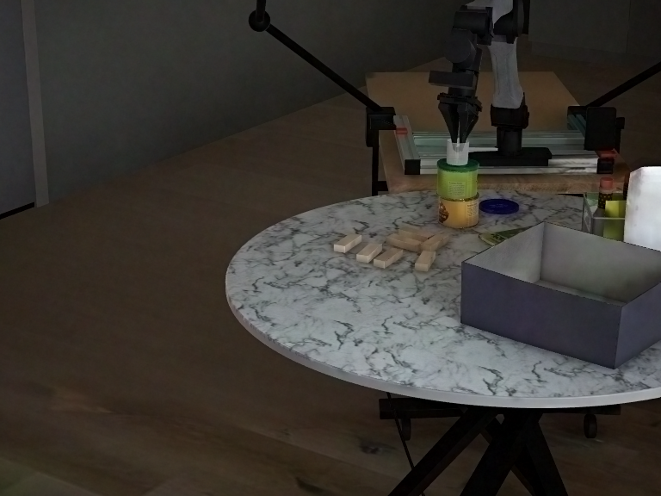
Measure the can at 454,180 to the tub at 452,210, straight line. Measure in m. 0.07
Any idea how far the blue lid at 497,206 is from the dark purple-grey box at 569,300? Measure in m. 0.77
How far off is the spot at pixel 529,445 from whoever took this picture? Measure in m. 2.67
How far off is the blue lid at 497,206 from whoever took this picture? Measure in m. 2.93
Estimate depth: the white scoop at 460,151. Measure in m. 2.77
